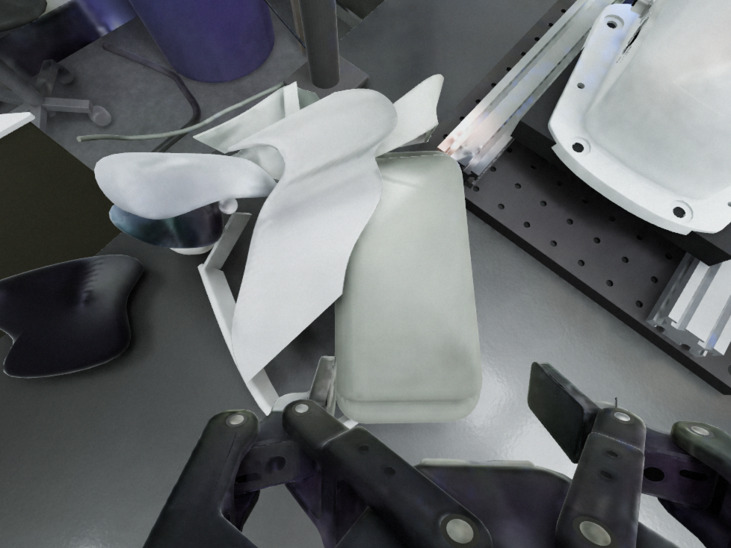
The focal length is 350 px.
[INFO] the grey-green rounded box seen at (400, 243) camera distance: 20.0 centimetres
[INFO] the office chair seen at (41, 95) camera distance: 115.9 centimetres
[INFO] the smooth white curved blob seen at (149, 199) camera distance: 15.5 centimetres
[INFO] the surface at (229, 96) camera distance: 133.3 centimetres
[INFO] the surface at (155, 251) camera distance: 28.2 centimetres
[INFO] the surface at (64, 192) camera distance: 50.8 centimetres
